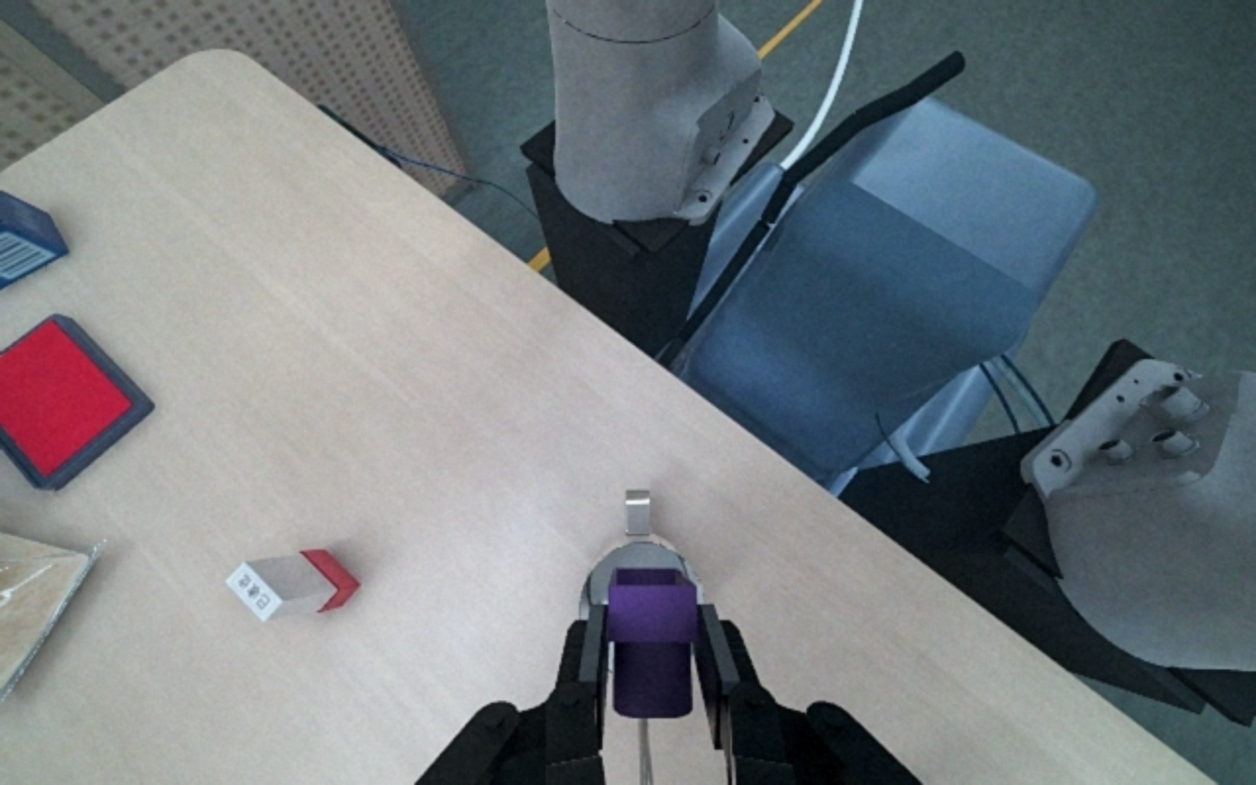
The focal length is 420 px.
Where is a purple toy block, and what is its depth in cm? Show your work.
Position in the image: (650, 638)
Opposite edges: (614, 642), (690, 642)
Apparent size = 690 - 614 = 76 px
Physical size ~ 2.7 cm
Distance = focal length * physical size / apparent size = 420 * 2.7 / 76 = 14.9 cm
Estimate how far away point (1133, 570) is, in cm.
25.4
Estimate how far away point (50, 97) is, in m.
0.59
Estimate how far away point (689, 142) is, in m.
0.31
